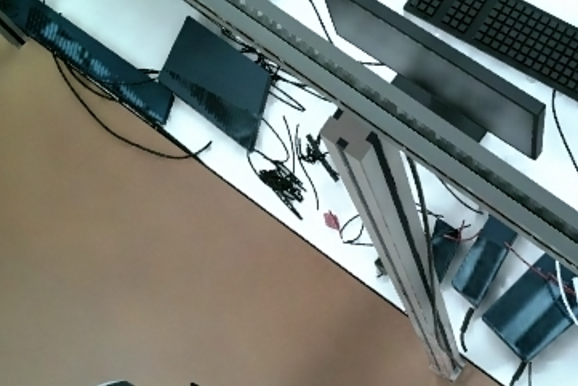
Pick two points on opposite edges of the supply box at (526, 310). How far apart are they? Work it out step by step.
Physical size ~ 12.2 cm
Opposite edges: (506, 290), (555, 339)
Size in the image = sqrt((555 - 506)**2 + (339 - 290)**2) = 69 px
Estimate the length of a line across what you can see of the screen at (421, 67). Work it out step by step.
Physical size ~ 47.5 cm
Opposite edges: (326, 9), (542, 142)
Size in the image = sqrt((542 - 326)**2 + (142 - 9)**2) = 254 px
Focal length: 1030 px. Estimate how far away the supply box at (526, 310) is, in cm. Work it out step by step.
Depth = focal length * physical size / size in the image = 1030 * 12.2 / 69 = 182.1 cm
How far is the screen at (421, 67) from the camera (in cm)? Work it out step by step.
Depth = focal length * physical size / size in the image = 1030 * 47.5 / 254 = 192.6 cm
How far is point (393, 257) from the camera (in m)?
1.034
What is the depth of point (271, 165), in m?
2.032
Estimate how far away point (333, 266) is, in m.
1.944
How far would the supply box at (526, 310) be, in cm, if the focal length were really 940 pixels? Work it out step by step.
Depth = focal length * physical size / size in the image = 940 * 12.2 / 69 = 166.2 cm
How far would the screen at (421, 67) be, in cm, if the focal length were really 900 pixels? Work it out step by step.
Depth = focal length * physical size / size in the image = 900 * 47.5 / 254 = 168.3 cm
